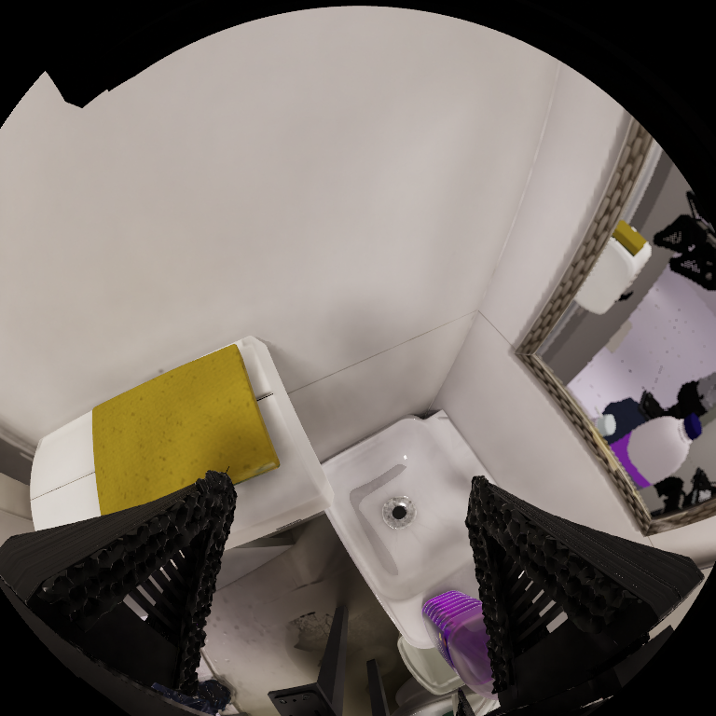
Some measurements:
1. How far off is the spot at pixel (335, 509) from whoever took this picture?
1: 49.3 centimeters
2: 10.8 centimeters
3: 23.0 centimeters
1: 49.3 centimeters
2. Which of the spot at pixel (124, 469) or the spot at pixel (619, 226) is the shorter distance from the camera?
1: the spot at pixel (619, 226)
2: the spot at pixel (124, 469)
2: the spot at pixel (124, 469)
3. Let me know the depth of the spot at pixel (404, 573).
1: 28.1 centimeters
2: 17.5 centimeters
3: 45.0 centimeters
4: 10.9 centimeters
3: 45.0 centimeters
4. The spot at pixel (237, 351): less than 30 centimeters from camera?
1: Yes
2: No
1: Yes
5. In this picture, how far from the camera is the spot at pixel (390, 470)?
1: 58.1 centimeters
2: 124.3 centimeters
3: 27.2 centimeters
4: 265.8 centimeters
1: 58.1 centimeters
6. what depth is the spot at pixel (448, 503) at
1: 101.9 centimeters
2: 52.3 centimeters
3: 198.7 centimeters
2: 52.3 centimeters
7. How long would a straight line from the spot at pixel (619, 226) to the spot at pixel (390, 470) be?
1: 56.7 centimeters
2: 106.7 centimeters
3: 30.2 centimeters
1: 56.7 centimeters
